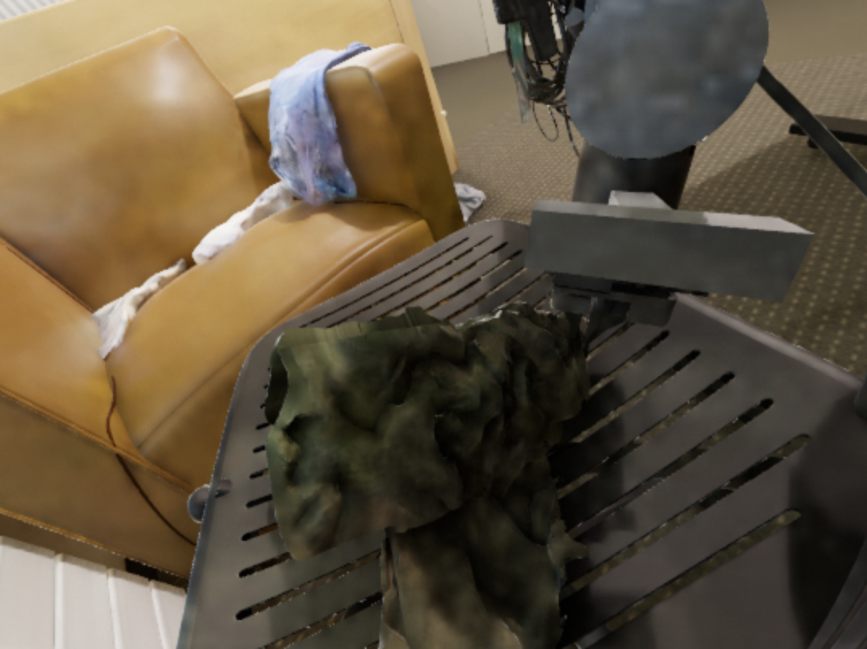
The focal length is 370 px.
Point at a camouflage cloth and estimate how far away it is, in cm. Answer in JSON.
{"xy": [467, 507], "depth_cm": 24.2}
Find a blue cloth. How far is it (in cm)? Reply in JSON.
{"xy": [297, 112], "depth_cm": 63.1}
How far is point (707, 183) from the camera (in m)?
1.132
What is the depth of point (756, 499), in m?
0.222
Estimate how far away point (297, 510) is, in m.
0.203
